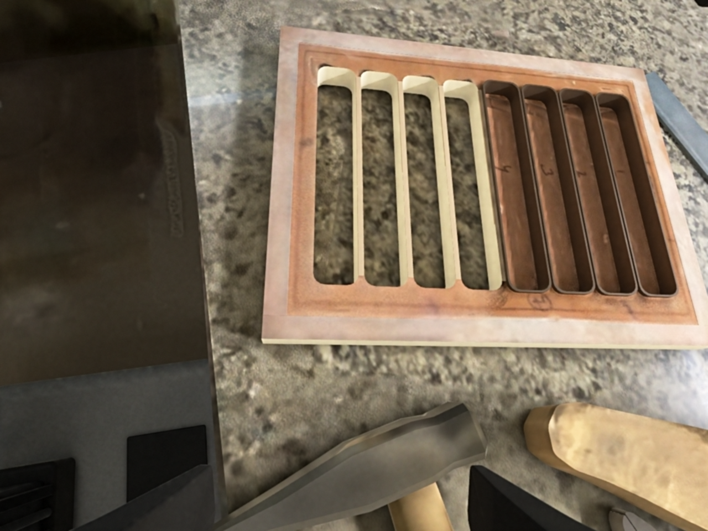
In the depth comparison of the spot at column 192, row 367 and the tan wooden block at column 677, row 453, the closer one is the tan wooden block at column 677, row 453.
The hammer at column 424, row 452 and the spot at column 477, row 333 differ in depth, and the closer of them is the hammer at column 424, row 452.
From the lens, the spot at column 564, row 291 is about 213 mm away.
In the real scene, the spot at column 240, row 514 and the hammer at column 424, row 452 are separated by 74 mm, point to point.
From where the picture was taken, the spot at column 402, row 511 is about 174 mm away.
The Euclidean distance from the spot at column 477, row 333 to the tan wooden block at column 677, row 453 measures 100 mm.
